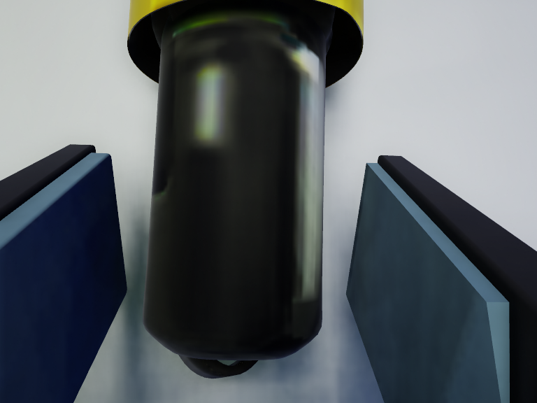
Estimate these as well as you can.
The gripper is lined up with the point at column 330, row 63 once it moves 21 millimeters right and 27 millimeters up.
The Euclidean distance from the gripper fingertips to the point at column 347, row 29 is 49 millimeters.
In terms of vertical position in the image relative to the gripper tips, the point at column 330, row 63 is further up.
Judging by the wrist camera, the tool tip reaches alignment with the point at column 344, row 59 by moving up.
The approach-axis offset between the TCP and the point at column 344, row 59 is 24 millimeters.
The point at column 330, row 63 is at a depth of 89 millimeters.
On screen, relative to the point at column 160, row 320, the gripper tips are higher.
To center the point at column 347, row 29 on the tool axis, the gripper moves 24 millimeters right and 34 millimeters up.
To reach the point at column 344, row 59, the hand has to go right.
